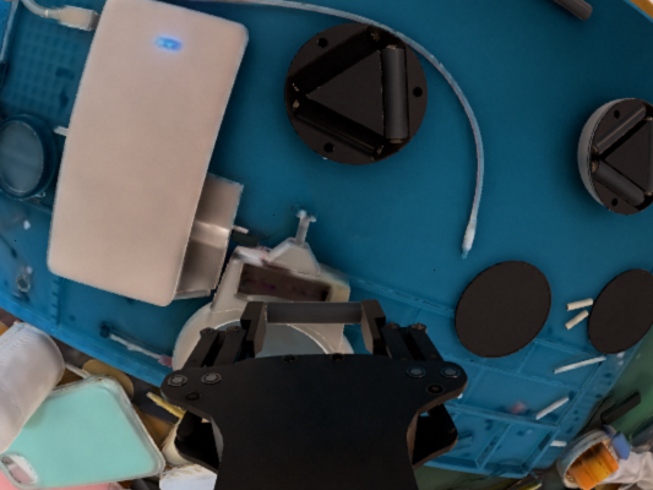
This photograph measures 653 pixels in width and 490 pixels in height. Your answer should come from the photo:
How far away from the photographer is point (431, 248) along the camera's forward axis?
23.2 centimetres

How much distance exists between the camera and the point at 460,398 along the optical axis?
26.9 centimetres

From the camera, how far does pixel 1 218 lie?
22.9 centimetres

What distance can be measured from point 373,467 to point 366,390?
3.0 centimetres

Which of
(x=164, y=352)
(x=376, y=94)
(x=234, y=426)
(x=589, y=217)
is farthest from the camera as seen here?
(x=164, y=352)

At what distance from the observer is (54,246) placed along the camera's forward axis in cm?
19.3

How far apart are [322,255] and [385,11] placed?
136 mm

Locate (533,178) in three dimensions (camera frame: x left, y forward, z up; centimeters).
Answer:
(-11.9, 21.8, 3.6)

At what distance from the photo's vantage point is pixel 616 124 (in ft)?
0.604

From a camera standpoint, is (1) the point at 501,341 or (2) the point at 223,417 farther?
(1) the point at 501,341

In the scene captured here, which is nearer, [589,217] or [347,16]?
[347,16]

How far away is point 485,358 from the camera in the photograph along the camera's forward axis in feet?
0.846

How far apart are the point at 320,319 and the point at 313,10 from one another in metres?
0.150

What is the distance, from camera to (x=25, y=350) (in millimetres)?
229

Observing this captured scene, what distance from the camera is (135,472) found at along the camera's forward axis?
270mm

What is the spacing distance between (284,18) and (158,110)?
0.079 meters

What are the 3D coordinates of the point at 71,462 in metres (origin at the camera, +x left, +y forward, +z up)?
(0.202, 0.265, -0.181)
